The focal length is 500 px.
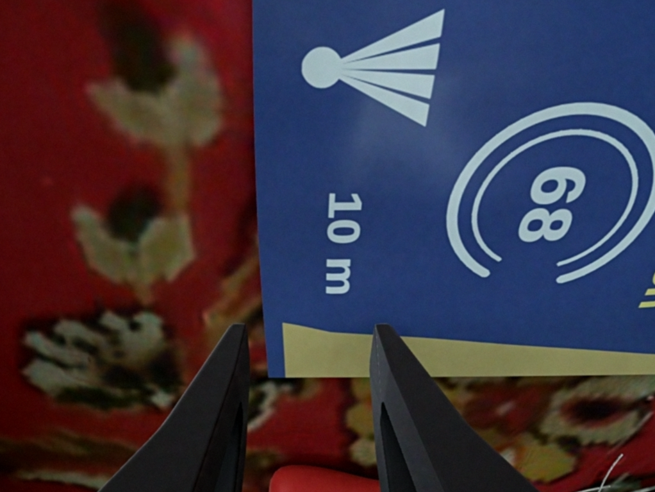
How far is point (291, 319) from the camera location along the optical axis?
158 mm

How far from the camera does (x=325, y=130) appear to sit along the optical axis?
12.3 centimetres

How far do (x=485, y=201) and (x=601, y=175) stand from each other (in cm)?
3.0

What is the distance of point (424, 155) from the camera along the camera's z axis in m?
0.128

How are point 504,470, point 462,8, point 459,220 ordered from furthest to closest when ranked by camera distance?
point 459,220 → point 462,8 → point 504,470

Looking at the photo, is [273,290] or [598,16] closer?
[598,16]

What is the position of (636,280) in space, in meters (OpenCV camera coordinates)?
(0.092, 0.010, 0.155)

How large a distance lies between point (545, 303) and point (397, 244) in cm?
5.3

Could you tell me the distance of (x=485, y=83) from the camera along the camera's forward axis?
118 mm

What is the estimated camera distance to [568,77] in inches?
4.70

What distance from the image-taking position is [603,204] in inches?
5.48

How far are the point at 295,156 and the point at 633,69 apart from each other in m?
0.082

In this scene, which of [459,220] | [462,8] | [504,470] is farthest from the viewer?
[459,220]

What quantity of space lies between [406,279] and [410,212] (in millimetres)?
23

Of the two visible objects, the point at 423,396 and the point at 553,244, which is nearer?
the point at 423,396

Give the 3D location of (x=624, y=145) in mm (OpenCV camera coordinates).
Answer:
(75, -25, 130)

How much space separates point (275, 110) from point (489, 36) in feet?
0.169

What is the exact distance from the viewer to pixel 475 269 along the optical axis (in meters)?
0.149

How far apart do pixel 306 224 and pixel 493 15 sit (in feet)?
0.221

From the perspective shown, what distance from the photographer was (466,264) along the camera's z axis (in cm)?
14.8

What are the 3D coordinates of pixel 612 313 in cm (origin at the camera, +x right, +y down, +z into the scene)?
(8.9, 2.1, 16.2)

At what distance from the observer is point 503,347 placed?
169 millimetres

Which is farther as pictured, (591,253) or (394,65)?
(591,253)
